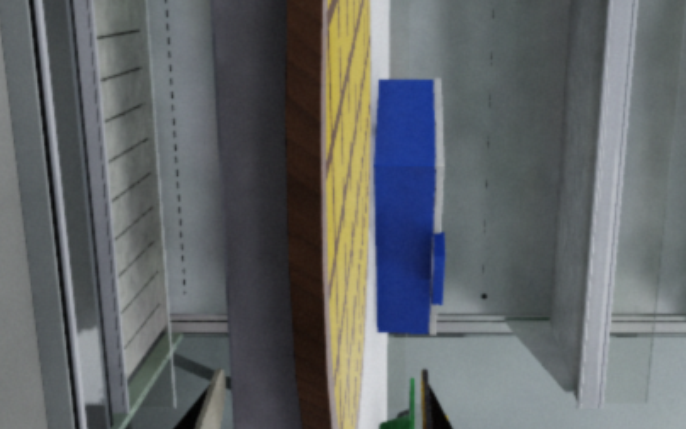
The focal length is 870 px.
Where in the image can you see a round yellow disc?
(330, 401)

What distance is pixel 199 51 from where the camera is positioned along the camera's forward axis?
151.8 cm

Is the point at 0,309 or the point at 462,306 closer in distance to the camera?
the point at 0,309

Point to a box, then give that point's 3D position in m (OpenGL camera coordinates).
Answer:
[399, 284], at (0.031, -0.038, -0.477)

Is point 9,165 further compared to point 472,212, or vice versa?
point 472,212

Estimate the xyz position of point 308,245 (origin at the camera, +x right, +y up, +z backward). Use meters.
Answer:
(-0.005, -0.004, -0.126)

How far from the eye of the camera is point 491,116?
1.527m

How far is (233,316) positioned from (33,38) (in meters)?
0.949

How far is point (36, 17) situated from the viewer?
1030 mm

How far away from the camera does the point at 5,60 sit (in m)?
1.038

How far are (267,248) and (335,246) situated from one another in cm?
2.5

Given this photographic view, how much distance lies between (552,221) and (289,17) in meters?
1.501

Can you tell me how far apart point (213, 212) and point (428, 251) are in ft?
3.820

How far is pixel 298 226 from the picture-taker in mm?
126

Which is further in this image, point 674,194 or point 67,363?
point 674,194

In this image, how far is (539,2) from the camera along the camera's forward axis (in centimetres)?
147.5

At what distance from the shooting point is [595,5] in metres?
1.241

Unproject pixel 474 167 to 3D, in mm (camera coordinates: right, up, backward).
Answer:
(235, 85, -1551)

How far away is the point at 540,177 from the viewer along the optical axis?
5.091 ft
